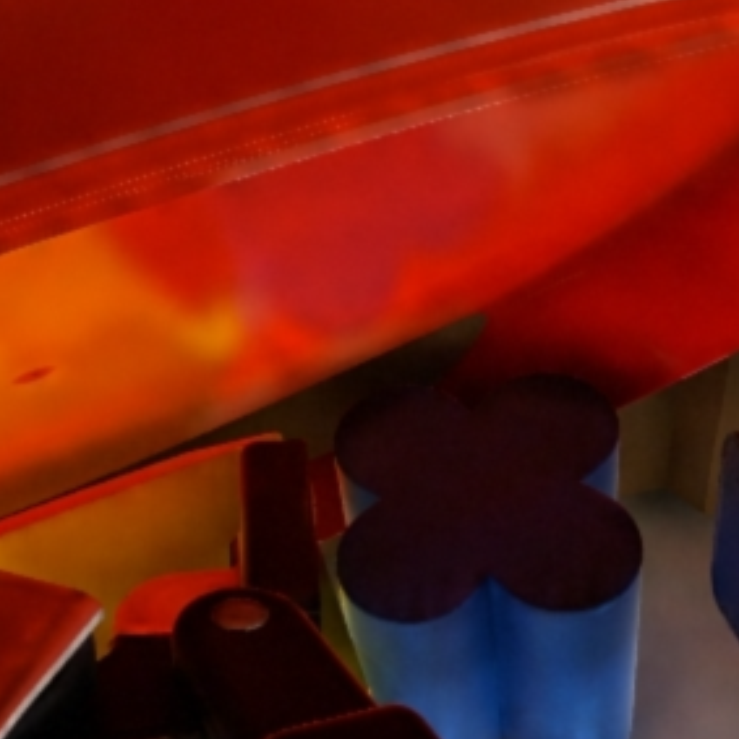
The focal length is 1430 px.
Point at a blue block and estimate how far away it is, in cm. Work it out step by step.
Location: (463, 583)
Edge pixels: (336, 574), (642, 574)
Apparent span = 642 - 336 = 306 px
Real span ~ 3.6 cm
Depth = focal length * real span / apparent span = 1430 * 3.6 / 306 = 16.8 cm
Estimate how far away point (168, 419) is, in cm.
17.9
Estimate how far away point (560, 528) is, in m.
0.172
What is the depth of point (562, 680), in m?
0.175
